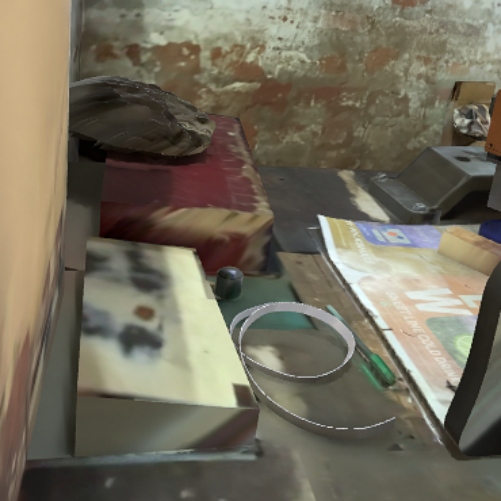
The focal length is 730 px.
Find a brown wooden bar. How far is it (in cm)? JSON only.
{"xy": [458, 248], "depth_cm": 100.5}
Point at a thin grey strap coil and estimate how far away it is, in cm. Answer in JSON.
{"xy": [363, 433], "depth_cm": 65.9}
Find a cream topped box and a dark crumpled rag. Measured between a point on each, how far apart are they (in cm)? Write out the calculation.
Cream topped box: at (146, 374), depth ≈ 64.8 cm
Dark crumpled rag: at (121, 122), depth ≈ 98.4 cm
Offset across the image ≈ 25.1 cm
Depth offset = 98.4 − 64.8 = 33.6 cm
Distance = √(offset across the image² + depth offset²) = √(25.1² + 33.6²) = 41.9 cm
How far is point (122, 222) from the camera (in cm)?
89.6
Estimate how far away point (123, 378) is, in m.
0.635
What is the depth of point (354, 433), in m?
0.658
